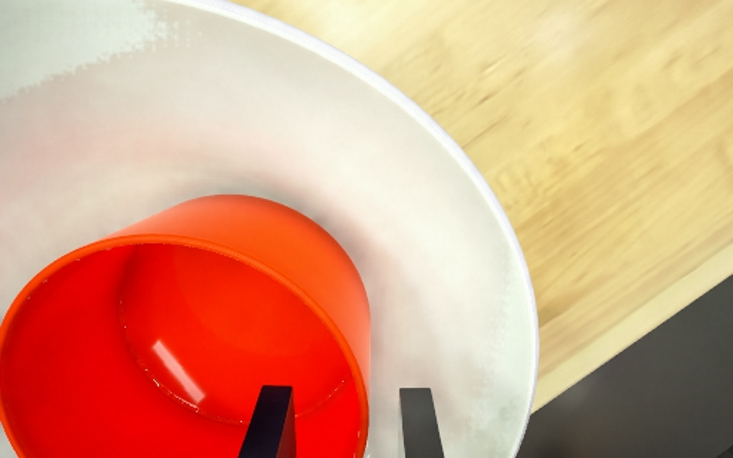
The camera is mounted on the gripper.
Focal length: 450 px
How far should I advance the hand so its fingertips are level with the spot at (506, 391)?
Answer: approx. 0.9cm
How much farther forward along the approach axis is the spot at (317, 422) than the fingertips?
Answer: approx. 3.4cm
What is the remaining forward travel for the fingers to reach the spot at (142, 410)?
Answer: approx. 3.4cm
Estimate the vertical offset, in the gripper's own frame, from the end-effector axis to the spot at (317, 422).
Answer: 2.8cm down
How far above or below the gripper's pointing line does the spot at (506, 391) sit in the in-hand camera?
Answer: 0.2cm up
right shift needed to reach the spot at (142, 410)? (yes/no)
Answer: no
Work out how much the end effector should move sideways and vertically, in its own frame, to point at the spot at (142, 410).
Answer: 6.8cm left, 2.3cm down
